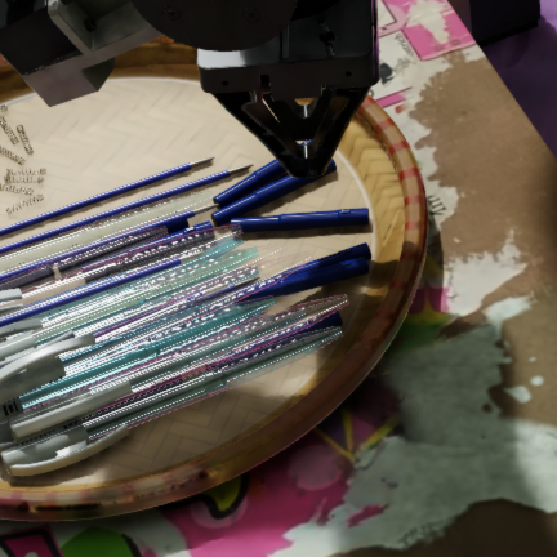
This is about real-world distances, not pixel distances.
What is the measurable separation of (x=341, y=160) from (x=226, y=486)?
0.173m

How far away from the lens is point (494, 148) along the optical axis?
1.071 meters

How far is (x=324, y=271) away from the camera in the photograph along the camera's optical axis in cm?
102.0

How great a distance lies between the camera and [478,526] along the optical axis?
943 millimetres

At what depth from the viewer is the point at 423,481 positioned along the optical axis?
3.148 ft

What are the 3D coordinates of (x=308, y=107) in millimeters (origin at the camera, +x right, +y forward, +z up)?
(12, 1021, 68)

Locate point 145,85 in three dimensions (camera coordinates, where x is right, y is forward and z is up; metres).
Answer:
(-0.059, 1.119, 0.085)

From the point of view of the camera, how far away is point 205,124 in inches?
43.22

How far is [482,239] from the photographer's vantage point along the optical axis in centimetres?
103.8

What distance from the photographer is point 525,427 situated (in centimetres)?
97.1

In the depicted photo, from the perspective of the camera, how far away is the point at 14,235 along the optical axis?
1067 mm

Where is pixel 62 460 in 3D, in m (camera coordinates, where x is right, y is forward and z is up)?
(-0.083, 0.975, -0.070)

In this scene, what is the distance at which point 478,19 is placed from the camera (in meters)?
1.513

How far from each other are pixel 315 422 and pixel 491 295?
98 millimetres

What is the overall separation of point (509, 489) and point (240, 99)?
17.9cm
